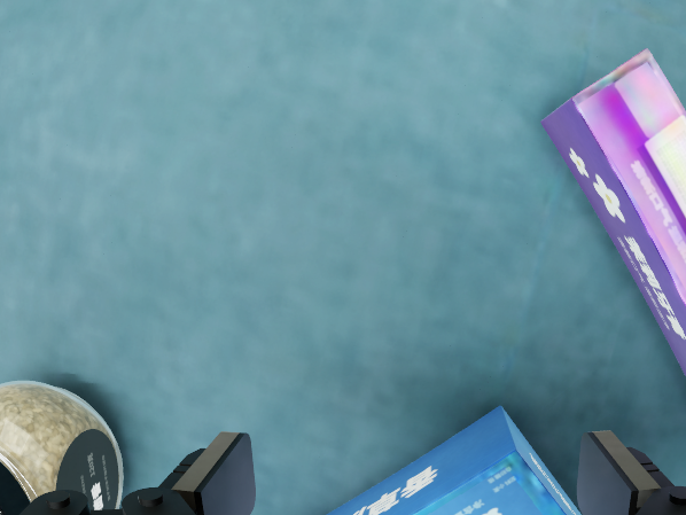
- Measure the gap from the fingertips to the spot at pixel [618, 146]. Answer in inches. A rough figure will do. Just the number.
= 5
